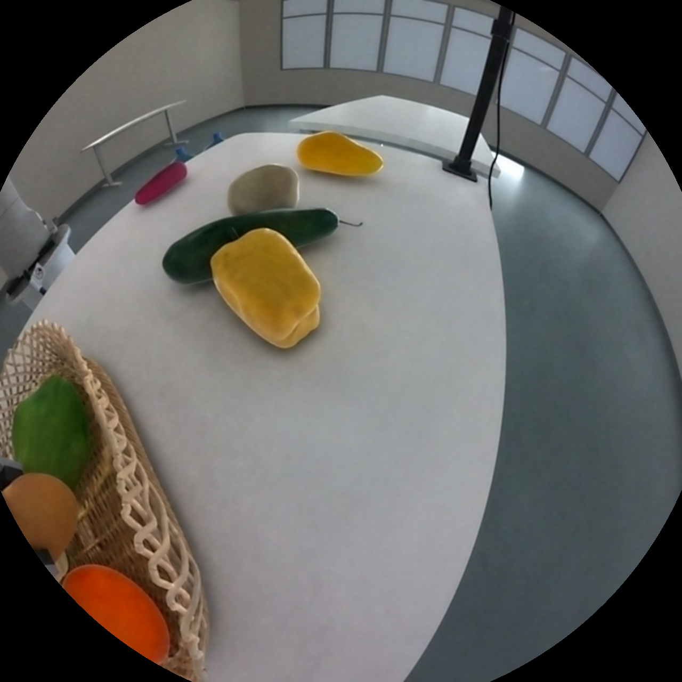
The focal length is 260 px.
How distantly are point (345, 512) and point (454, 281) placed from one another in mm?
220

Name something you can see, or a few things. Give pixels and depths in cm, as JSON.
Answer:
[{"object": "yellow vegetable", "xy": [267, 272], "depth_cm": 15.2}, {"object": "mango", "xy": [332, 154], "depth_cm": 28.4}, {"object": "purple red sweet potato", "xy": [167, 175], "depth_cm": 28.3}]

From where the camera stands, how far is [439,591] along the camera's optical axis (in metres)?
0.10

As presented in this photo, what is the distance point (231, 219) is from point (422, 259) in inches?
7.34

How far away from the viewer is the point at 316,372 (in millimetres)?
178

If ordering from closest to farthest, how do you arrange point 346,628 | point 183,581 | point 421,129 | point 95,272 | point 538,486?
point 183,581
point 346,628
point 95,272
point 421,129
point 538,486

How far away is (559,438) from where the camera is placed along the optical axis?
86.1 centimetres

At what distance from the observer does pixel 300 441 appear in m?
0.15

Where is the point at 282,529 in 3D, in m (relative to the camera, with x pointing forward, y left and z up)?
(0.124, 0.036, -0.115)

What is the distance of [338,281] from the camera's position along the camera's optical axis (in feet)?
0.72

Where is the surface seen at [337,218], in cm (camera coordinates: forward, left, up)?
(22.5, 0.4, 11.7)

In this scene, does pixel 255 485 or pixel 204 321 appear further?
pixel 204 321

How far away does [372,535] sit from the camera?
125 mm

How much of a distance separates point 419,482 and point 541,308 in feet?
5.46

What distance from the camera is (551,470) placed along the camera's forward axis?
0.79 m

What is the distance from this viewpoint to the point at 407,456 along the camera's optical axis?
0.15 metres

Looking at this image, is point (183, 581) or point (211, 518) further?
point (211, 518)

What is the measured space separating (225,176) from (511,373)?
1284mm
